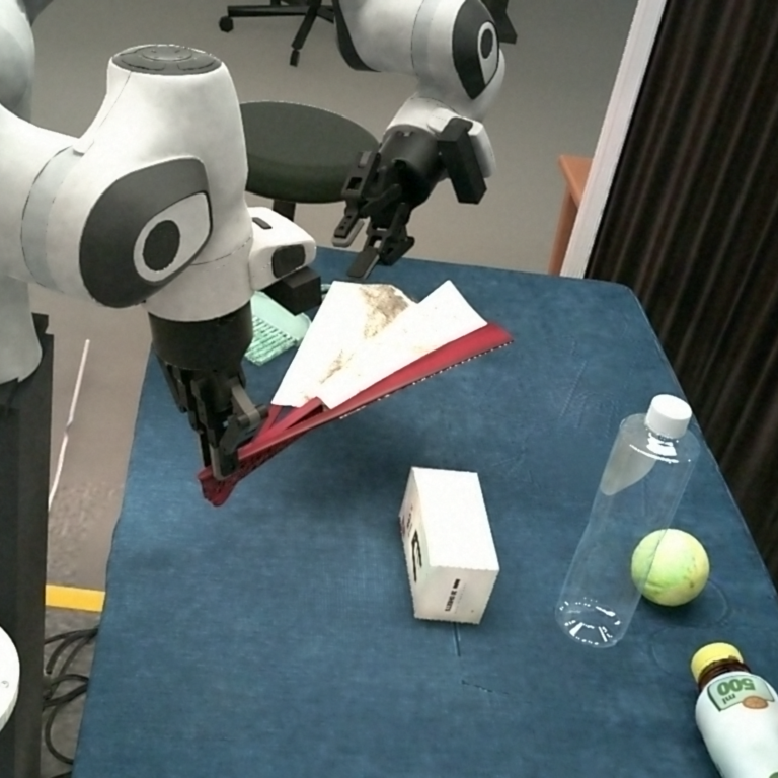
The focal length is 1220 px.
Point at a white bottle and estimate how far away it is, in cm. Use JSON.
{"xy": [751, 746], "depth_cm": 88.4}
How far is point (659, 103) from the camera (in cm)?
151.9
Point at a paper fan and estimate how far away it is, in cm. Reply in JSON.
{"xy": [371, 337], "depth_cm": 114.3}
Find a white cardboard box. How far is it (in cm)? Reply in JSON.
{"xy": [456, 546], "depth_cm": 100.7}
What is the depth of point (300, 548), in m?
1.067
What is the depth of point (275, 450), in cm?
102.3
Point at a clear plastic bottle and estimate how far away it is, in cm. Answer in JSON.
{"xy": [650, 502], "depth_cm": 92.7}
